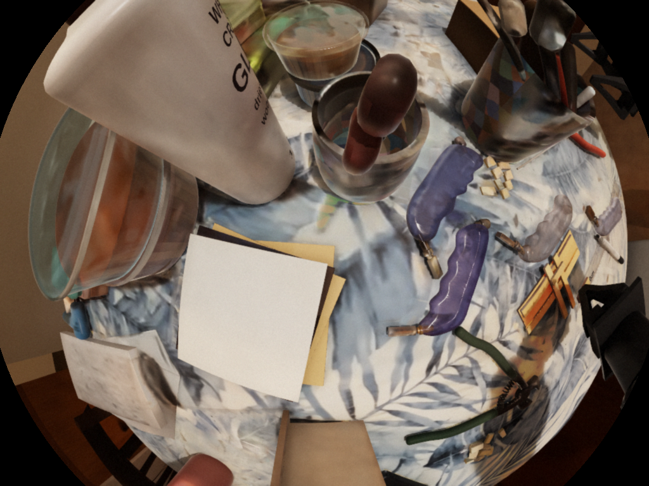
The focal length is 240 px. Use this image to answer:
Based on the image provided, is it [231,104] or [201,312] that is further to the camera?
[201,312]

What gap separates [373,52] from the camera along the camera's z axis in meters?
0.19

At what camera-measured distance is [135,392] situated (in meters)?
0.22

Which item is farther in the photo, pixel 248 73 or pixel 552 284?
pixel 552 284

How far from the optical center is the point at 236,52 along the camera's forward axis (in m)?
0.08

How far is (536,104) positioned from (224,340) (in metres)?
0.36

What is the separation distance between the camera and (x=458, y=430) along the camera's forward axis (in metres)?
0.19

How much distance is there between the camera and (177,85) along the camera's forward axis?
0.06m

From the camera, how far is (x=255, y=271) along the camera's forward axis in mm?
213

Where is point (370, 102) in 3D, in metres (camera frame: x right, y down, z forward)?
(0.009, -0.028, 0.040)

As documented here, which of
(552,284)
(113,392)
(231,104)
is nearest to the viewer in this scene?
(231,104)

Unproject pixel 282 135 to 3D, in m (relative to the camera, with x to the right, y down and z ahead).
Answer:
(-0.035, -0.089, 0.178)

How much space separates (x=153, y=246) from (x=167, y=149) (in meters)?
0.12

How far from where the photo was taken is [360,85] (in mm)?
156

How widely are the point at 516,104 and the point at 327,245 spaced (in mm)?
225

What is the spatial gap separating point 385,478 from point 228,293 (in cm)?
31.2

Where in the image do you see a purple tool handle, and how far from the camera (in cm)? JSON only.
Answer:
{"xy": [427, 196], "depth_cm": 20.8}

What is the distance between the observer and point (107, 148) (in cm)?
9.2
